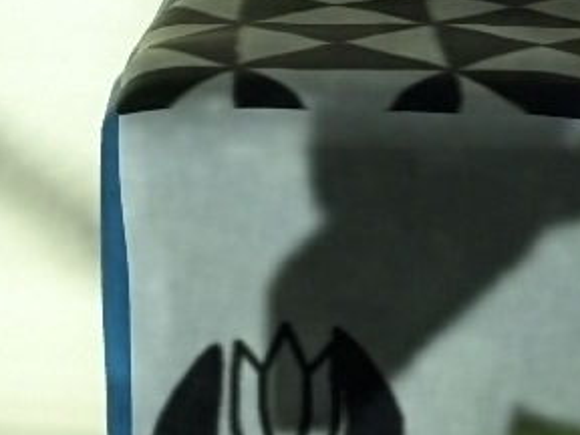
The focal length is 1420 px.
Q: how far is it the square plush toy at pixel [351, 274] to the surface at [359, 365]
A: ~12 millimeters
Q: depth from camera for the square plush toy at pixel [351, 274]
A: Maybe 168 millimeters.
Q: Give me the depth of the surface at [438, 387].
A: Looks like 173 millimeters.
Q: Can you see whether the surface at [427, 27] or the surface at [466, 109] is farther from the camera?
A: Looks like the surface at [427, 27].
